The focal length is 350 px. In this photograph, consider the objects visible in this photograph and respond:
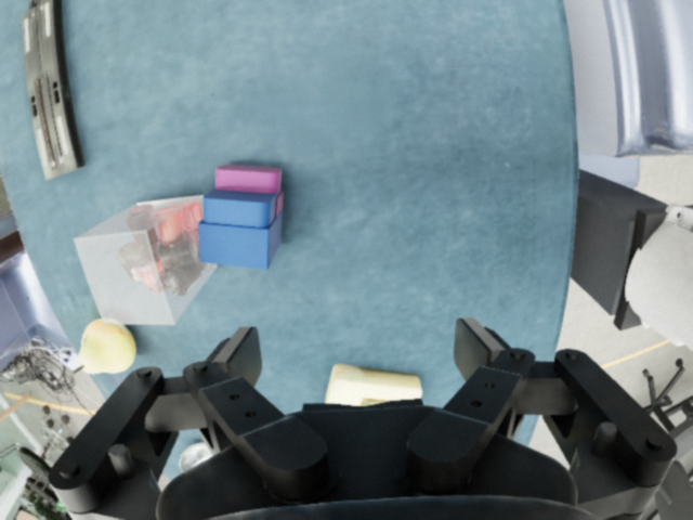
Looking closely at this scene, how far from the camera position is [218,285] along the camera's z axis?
371 mm

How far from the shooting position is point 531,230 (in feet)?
1.115

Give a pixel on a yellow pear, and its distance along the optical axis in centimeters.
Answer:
(107, 338), 34.7 centimeters

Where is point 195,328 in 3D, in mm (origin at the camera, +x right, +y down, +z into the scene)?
(-186, 84, 396)

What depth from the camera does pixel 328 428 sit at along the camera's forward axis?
0.074m

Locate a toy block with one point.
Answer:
(245, 226)

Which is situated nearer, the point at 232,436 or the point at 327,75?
the point at 232,436

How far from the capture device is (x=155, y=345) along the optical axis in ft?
1.346

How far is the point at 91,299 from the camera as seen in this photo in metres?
0.384

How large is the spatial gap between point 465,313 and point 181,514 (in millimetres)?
376

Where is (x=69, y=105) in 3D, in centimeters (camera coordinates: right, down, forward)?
(-30.7, -17.1, 27.5)

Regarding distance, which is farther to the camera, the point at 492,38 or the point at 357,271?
the point at 357,271

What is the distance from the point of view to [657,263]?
0.302 meters

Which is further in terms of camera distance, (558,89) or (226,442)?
(558,89)

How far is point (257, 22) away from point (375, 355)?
381mm

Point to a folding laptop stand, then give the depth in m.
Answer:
(52, 88), 0.255 m

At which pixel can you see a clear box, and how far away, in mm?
(164, 267), 251 mm

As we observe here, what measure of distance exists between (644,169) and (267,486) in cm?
161.4

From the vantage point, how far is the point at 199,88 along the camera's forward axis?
284 millimetres

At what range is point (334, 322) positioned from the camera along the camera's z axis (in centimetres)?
38.8

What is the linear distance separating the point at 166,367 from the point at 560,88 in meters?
0.587
